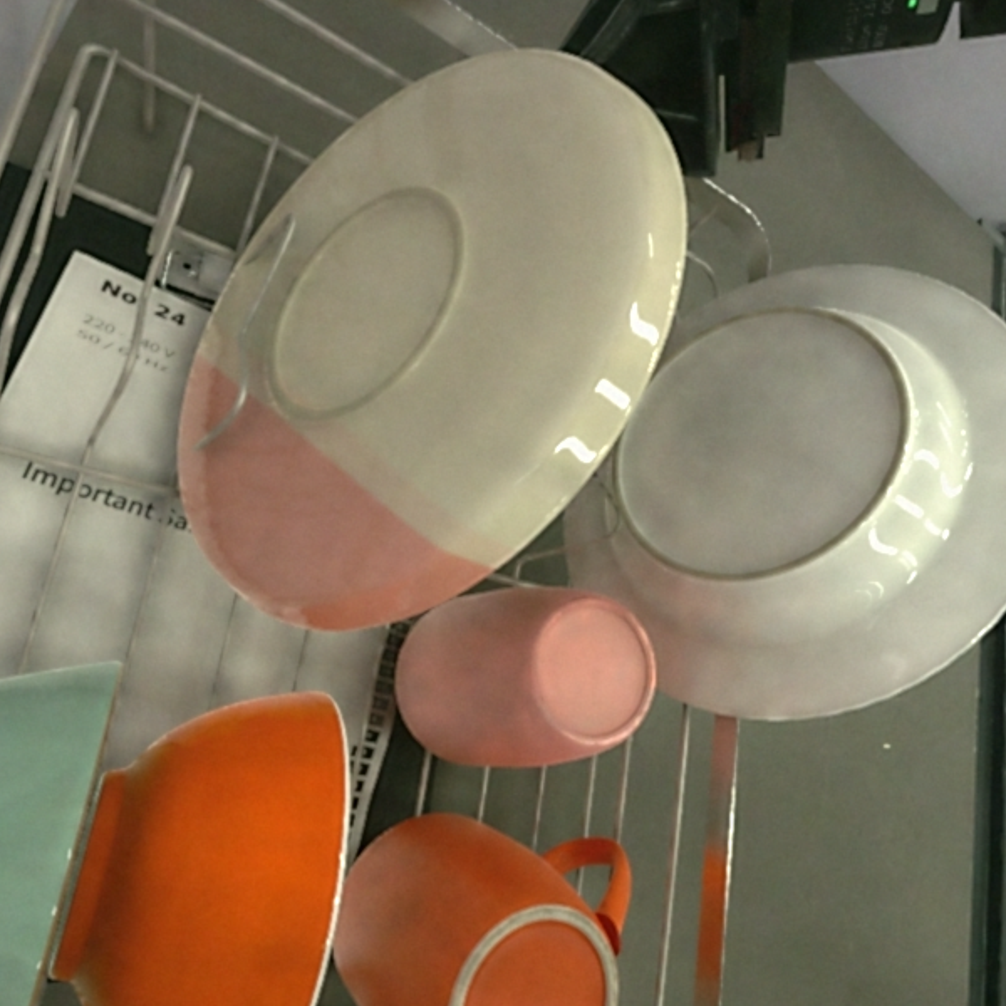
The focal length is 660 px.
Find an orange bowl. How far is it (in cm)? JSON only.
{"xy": [243, 871], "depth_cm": 16.7}
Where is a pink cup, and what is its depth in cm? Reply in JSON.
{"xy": [465, 664], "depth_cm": 23.6}
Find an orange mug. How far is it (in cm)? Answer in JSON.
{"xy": [507, 1001], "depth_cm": 19.7}
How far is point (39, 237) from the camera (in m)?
0.21
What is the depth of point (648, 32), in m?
0.23
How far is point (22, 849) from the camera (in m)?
0.14
